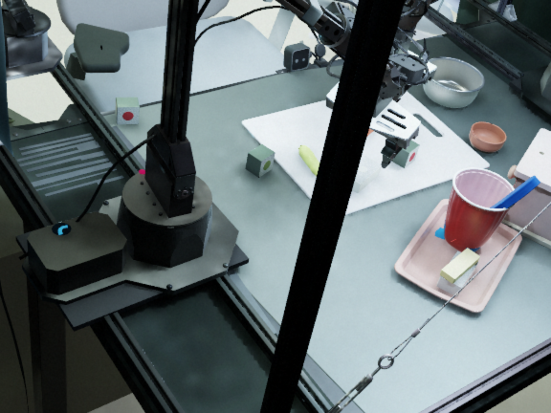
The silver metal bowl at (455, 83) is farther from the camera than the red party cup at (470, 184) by 0.37 m.
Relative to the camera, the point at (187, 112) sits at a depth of 1.05 m.
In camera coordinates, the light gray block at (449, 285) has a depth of 1.23 m.
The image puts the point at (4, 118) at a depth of 1.00 m.
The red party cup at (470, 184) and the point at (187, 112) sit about 0.50 m from each other.
